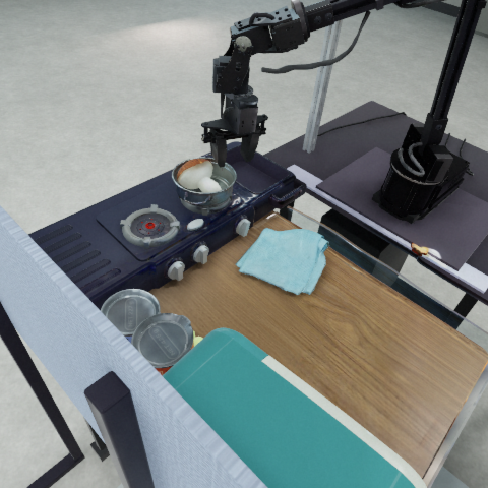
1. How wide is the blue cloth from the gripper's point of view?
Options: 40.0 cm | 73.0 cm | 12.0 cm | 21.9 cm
12.0 cm
